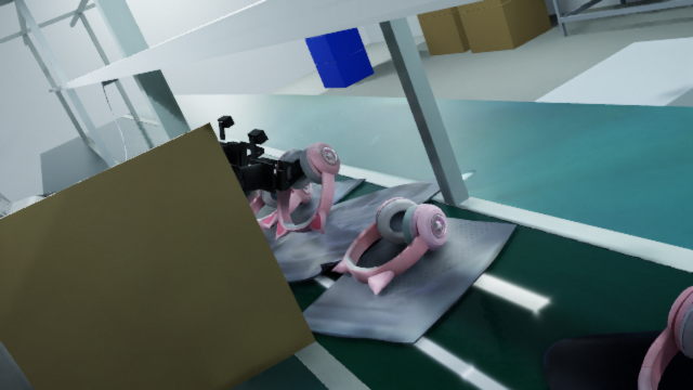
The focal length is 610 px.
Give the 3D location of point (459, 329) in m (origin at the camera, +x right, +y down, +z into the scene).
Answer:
(0.166, 0.197, 0.896)

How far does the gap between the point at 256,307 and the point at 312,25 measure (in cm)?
72.1

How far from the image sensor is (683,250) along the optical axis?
0.860 metres

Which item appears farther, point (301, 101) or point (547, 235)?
point (301, 101)

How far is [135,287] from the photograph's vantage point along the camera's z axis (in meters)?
0.902

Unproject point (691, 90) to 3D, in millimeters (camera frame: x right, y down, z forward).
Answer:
(875, -265, 1553)

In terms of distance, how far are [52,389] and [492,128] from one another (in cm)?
119.6

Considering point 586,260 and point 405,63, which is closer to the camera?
point 586,260

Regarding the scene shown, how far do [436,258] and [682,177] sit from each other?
43.7 centimetres

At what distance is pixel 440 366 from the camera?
0.838 metres

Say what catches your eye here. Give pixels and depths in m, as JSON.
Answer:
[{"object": "pink headphones", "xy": [319, 158], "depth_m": 1.306}]

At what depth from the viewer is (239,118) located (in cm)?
337.9

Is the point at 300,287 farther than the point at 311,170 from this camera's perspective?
No

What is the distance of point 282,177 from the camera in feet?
4.409

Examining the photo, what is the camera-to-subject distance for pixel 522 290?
36.35 inches

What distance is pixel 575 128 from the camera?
1.414m

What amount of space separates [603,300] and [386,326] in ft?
1.059

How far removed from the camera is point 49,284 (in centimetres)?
86.3
